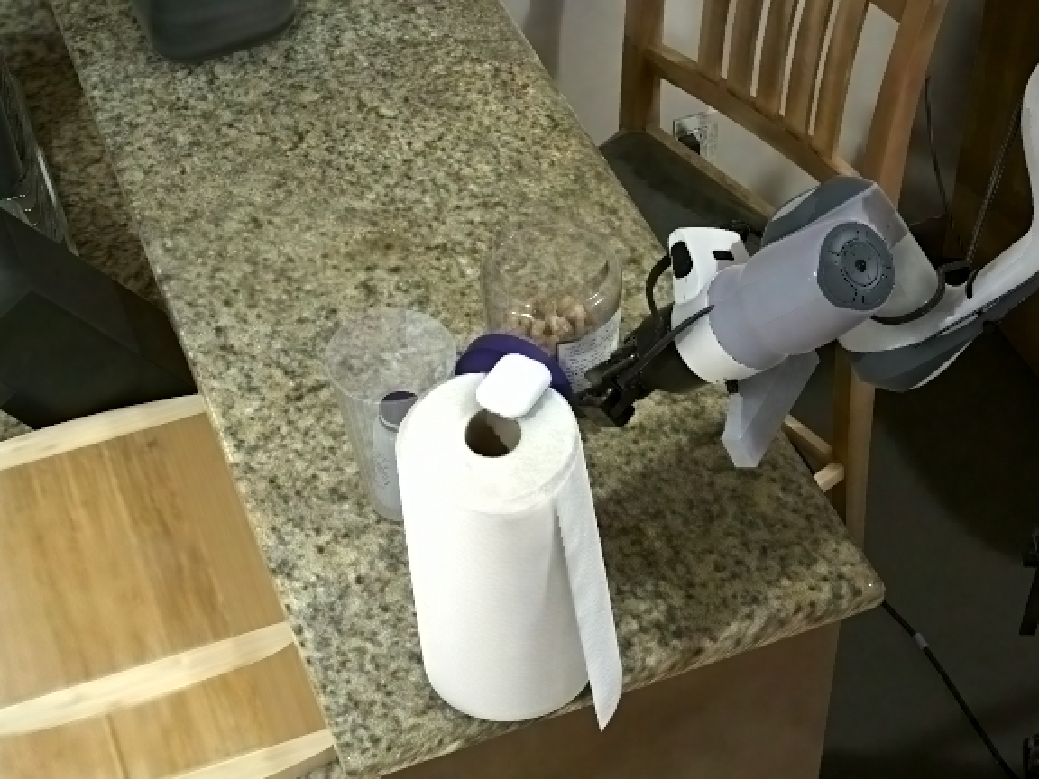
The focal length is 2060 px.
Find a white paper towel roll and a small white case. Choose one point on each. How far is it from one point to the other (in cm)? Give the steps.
White paper towel roll: pixel (478, 516), depth ≈ 151.2 cm
Small white case: pixel (527, 379), depth ≈ 156.9 cm
Offset across the image ≈ 10.7 cm
Depth offset = 156.9 − 151.2 = 5.7 cm
Total distance = √(offset across the image² + depth offset²) = √(10.7² + 5.7²) = 12.1 cm
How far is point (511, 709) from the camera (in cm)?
169.3
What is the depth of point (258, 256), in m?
2.112
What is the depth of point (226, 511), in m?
2.005
